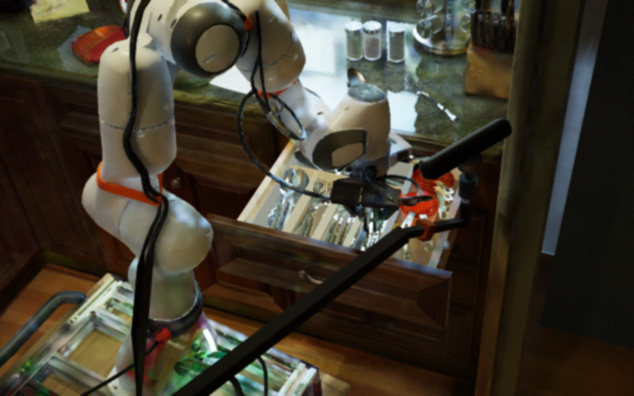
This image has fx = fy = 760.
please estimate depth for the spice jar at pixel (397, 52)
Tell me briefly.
188 centimeters.
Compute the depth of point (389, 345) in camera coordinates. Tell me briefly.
223 centimeters.
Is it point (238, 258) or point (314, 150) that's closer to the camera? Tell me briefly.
Point (314, 150) is closer to the camera.
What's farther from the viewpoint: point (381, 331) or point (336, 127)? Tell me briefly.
It's point (381, 331).
